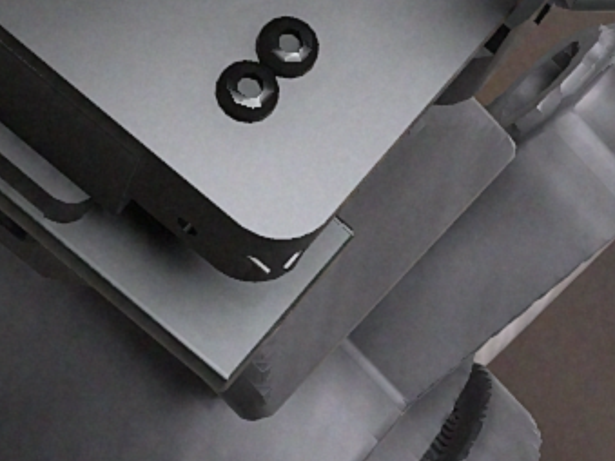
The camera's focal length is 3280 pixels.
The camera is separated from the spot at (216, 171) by 299 mm.
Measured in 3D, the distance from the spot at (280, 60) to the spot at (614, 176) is 140 mm.
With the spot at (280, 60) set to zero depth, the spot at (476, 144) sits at 109 mm.
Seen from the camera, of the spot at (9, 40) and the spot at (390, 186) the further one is the spot at (390, 186).
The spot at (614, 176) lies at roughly 435 mm from the camera.
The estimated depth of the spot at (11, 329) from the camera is 431 mm.
